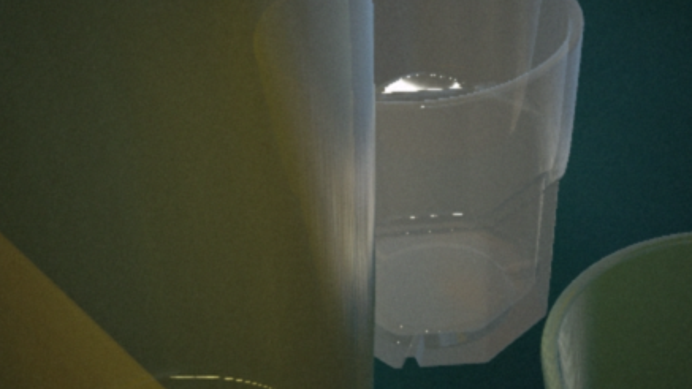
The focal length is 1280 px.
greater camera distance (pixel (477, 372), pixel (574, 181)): pixel (574, 181)
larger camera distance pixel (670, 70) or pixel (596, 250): pixel (670, 70)
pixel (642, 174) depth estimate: 41.6 centimeters
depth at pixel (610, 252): 38.5 centimeters
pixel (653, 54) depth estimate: 47.9 centimeters
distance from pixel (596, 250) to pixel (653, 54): 12.4 centimeters
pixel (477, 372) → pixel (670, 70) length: 17.5 centimeters
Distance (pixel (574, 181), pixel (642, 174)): 2.2 centimeters
